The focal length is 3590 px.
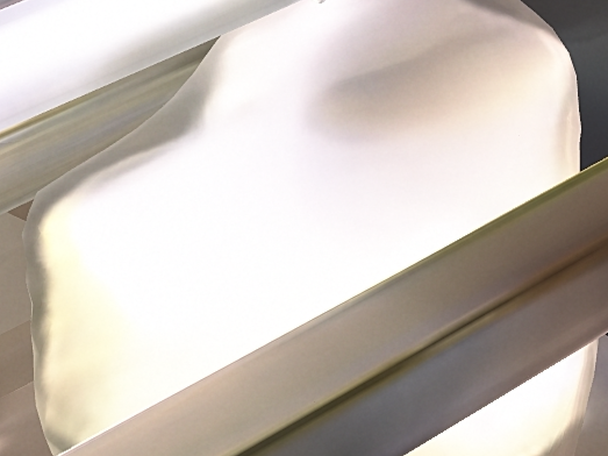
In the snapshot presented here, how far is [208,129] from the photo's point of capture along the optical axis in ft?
3.649

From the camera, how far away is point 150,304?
1124 millimetres

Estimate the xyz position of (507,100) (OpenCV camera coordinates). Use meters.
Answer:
(0.058, -0.036, 1.021)

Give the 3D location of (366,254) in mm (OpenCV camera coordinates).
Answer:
(18, 8, 1058)

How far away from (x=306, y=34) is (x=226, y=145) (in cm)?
4.8

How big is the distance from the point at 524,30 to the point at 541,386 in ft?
0.334

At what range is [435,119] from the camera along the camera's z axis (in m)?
1.041

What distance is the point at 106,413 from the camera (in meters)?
1.150

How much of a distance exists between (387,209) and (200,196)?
0.080m

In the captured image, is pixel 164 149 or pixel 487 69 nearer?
pixel 487 69

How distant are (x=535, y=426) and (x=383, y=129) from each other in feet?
0.326

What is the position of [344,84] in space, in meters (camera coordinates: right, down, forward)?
(0.012, -0.042, 1.062)

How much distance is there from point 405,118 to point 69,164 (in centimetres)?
13.4

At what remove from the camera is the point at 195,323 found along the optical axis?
3.652 ft

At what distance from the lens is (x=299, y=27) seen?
1.079 meters

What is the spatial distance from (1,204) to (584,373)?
196 millimetres

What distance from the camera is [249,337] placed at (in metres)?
1.097

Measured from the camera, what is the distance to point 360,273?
1.060 meters

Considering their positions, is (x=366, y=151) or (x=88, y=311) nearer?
(x=366, y=151)

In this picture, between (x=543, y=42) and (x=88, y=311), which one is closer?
(x=543, y=42)

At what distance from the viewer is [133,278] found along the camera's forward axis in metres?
1.126
